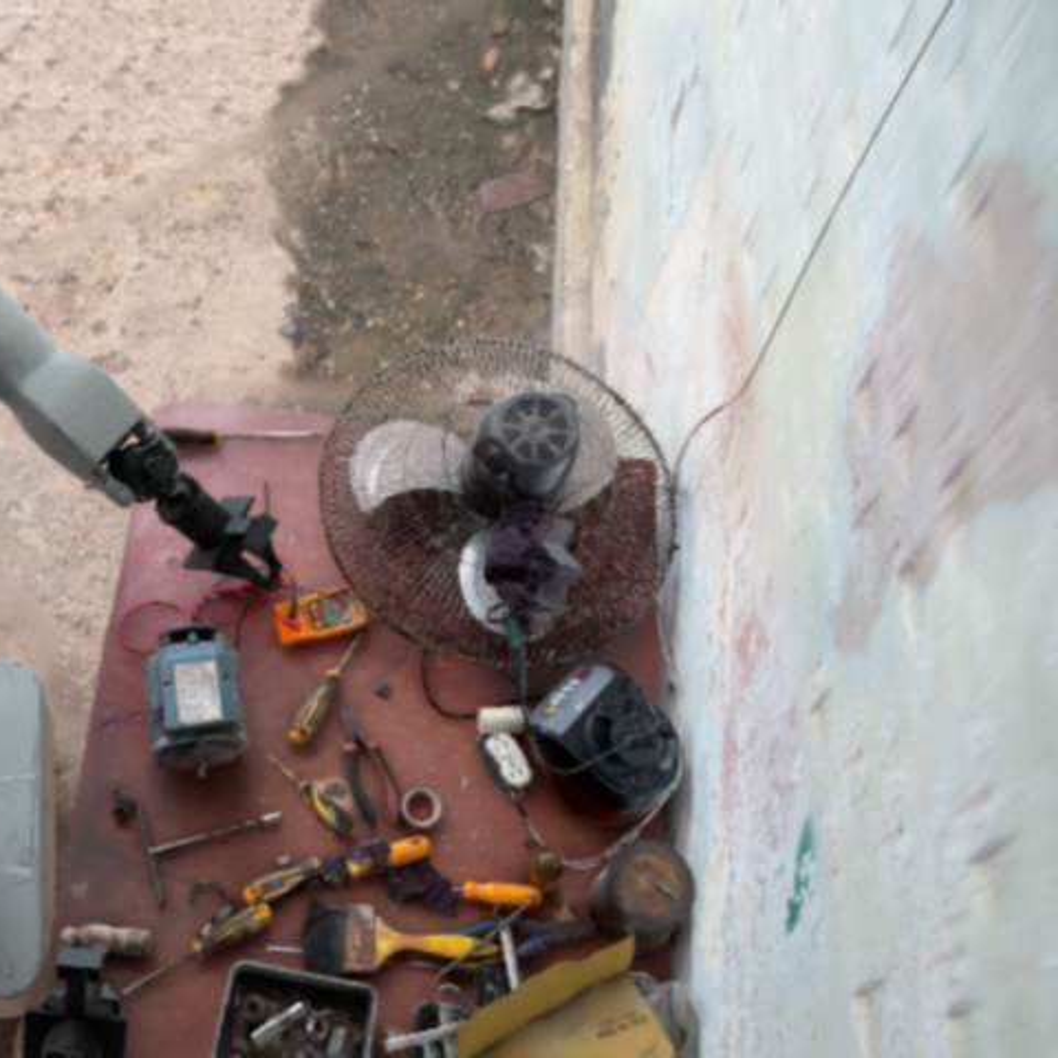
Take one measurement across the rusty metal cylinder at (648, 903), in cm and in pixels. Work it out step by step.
Actual size ≈ 9.2 cm
Edge pixels: (608, 867), (675, 927)
Size in the image = √((675 - 608)² + (927 - 867)²) = 90 px
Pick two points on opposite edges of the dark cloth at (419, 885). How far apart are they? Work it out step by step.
Actual size ≈ 8.3 cm
Edge pixels: (390, 877), (460, 898)
Size in the image = √((460 - 390)² + (898 - 877)²) = 73 px
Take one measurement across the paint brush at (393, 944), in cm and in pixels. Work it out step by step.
Actual size ≈ 18.2 cm
Edge pixels: (302, 936), (467, 951)
Size in the image = √((467 - 302)² + (951 - 936)²) = 166 px
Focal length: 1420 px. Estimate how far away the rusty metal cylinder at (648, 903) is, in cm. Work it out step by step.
Distance from the camera = focal length × actual size / size in the image = 1420 × 9.2 / 90 = 145.2 cm
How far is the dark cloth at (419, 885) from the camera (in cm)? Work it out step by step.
Distance from the camera = focal length × actual size / size in the image = 1420 × 8.3 / 73 = 161.5 cm
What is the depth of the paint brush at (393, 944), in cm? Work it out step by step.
Distance from the camera = focal length × actual size / size in the image = 1420 × 18.2 / 166 = 155.7 cm
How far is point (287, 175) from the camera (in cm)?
294.2
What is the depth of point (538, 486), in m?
1.619
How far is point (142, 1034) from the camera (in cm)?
151.5
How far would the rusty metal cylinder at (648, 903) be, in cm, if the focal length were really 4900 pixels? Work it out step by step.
Distance from the camera = focal length × actual size / size in the image = 4900 × 9.2 / 90 = 500.9 cm
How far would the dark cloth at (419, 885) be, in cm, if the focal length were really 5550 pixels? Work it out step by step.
Distance from the camera = focal length × actual size / size in the image = 5550 × 8.3 / 73 = 631.0 cm
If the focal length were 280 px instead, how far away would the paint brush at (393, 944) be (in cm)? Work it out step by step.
Distance from the camera = focal length × actual size / size in the image = 280 × 18.2 / 166 = 30.7 cm
